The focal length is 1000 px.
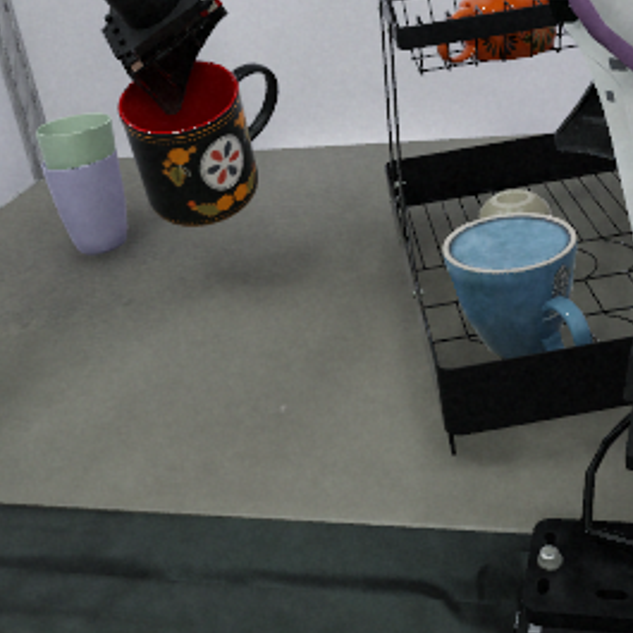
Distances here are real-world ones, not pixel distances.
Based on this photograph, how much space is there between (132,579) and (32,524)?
0.109m

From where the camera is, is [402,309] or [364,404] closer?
[364,404]

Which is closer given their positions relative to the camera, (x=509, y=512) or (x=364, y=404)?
(x=509, y=512)

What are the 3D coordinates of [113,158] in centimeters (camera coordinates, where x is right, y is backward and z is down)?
(-21.6, -107.4, -17.0)

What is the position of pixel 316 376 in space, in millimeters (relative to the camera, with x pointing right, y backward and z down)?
(1, -810, 45)

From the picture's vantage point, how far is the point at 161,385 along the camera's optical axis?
84.3cm

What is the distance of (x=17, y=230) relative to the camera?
48.40 inches

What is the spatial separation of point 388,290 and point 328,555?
1.123ft

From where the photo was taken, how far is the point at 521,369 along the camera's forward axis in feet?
2.099

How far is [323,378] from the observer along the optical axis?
805mm

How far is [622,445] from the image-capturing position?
0.662m

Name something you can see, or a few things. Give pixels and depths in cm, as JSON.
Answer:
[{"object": "light green cup", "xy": [84, 139], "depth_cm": 104.1}, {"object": "black dish rack", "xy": [526, 392], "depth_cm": 64.8}, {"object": "purple cup", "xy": [101, 218], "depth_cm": 108.4}, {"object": "black patterned cup", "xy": [197, 163], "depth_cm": 85.2}]

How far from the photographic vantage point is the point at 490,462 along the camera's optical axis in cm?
67.4

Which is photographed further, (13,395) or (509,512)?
(13,395)

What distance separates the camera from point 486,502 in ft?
2.102

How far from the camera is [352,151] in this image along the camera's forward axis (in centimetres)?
127.1

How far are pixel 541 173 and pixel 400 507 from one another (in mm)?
472

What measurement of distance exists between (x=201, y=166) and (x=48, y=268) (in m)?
0.323
